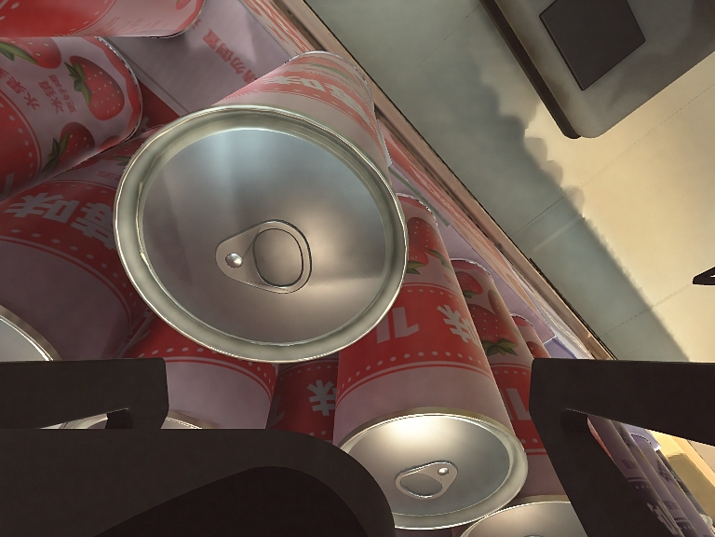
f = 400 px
depth gap the spot at (596, 243) vs the spot at (133, 388) (centimetres):
124.3
sensor-to-spot at (293, 6) distance (centimetres):
43.8
the spot at (693, 128) depth value (centimetres):
114.6
the spot at (598, 410) distance from lens (centimetres):
7.0
distance camera to the spot at (514, 305) (centimetres):
38.6
